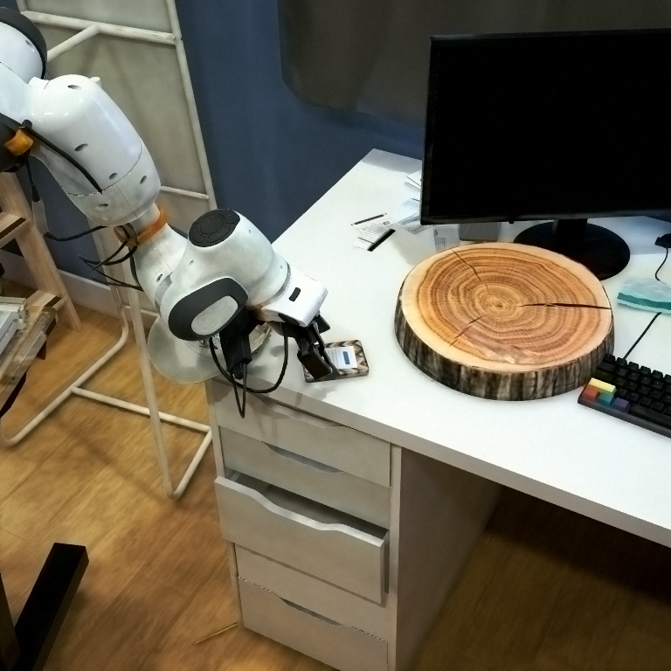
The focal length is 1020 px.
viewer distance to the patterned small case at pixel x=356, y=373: 1.59 meters
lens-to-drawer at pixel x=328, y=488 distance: 1.70 meters
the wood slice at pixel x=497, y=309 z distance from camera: 1.62 meters
